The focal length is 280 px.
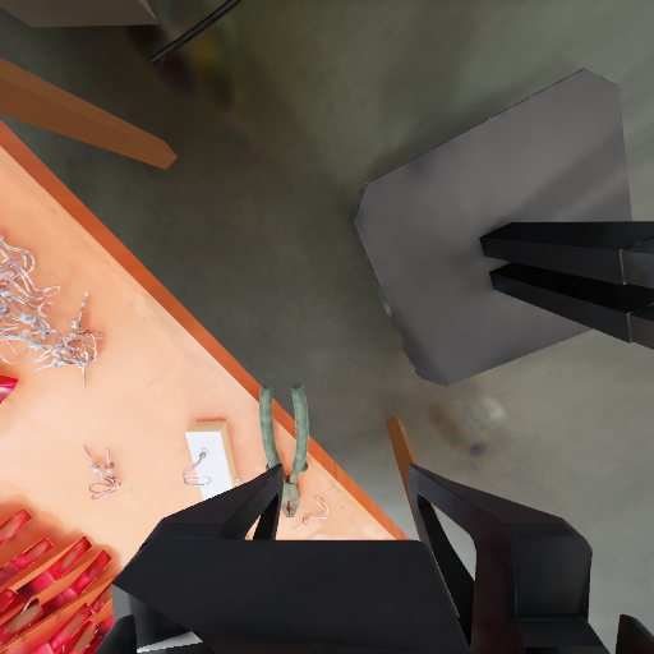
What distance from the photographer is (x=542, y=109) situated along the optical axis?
0.59 m

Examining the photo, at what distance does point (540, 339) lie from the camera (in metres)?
0.78

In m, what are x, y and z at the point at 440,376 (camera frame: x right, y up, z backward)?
(0.332, -0.145, -0.819)

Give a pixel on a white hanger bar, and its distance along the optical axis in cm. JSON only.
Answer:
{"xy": [206, 447], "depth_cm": 27.1}

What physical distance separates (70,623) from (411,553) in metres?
0.45

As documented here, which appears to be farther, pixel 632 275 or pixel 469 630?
pixel 632 275

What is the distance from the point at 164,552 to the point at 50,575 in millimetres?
411

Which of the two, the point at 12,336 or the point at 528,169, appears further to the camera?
the point at 528,169

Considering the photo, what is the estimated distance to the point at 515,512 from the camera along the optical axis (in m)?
0.08

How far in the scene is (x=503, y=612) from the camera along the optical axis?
0.07m

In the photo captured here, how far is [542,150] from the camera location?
24.37 inches

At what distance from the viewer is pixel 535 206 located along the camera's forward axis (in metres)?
0.66

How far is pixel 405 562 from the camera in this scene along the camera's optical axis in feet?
0.20

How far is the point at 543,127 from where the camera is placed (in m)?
0.60

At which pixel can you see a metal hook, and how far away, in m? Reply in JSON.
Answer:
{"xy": [32, 319], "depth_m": 0.225}

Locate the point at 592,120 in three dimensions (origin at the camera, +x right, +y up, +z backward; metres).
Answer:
(0.571, 0.444, -0.600)

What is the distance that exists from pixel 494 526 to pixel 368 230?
26.45 inches

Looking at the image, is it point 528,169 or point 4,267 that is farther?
point 528,169

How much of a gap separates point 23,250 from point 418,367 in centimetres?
79.5
